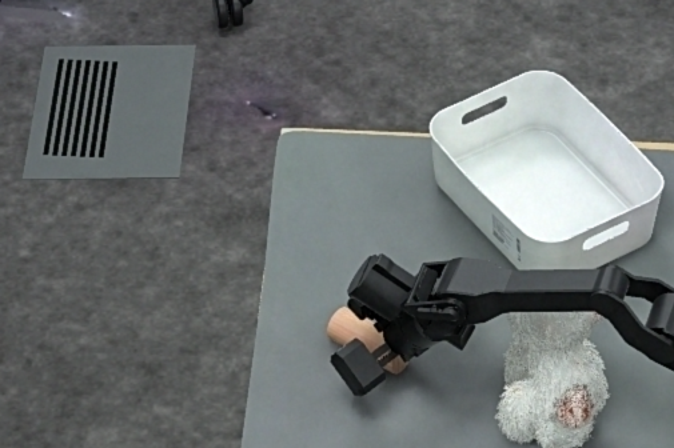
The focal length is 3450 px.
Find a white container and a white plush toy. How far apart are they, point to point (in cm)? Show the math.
White container: pixel (563, 166), depth ~ 453.2 cm
White plush toy: pixel (547, 391), depth ~ 413.5 cm
Offset across the image ~ 30.2 cm
Depth offset = 453.2 - 413.5 = 39.7 cm
Straight-line distance = sqrt(offset across the image**2 + depth offset**2) = sqrt(30.2**2 + 39.7**2) = 49.9 cm
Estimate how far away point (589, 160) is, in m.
4.528
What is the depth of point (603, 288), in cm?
394.8
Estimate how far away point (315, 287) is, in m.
4.376
